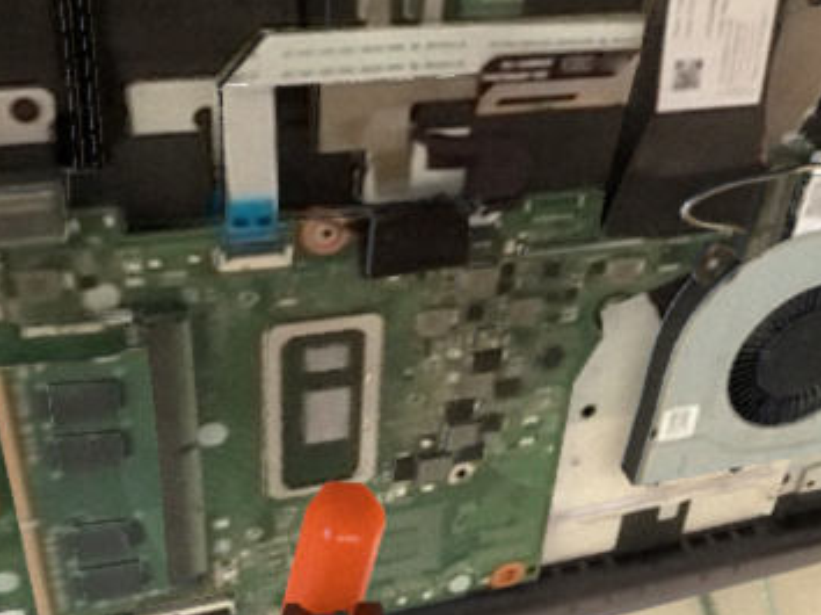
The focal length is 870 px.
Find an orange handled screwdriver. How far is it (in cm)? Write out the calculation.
Position in the image: (353, 516)
Opposite edges: (317, 614), (355, 483)
Span in pixels = sqrt((355 - 317)^2 + (614 - 483)^2) = 136 px
Physical span ≈ 2.0 cm
Distance = focal length * physical span / span in pixels = 870 * 2.0 / 136 = 12.8 cm
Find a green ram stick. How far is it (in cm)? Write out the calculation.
Position in the image: (63, 516)
Opposite edges: (14, 497), (159, 465)
Span in pixels = sqrt((159 - 14)^2 + (497 - 465)^2) = 148 px
Physical span ≈ 2.7 cm
Distance = focal length * physical span / span in pixels = 870 * 2.7 / 148 = 15.9 cm
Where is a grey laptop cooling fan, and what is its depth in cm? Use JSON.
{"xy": [789, 393], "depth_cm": 21.6}
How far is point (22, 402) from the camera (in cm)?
15.5
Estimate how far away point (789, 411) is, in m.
0.221
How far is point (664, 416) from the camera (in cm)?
20.5
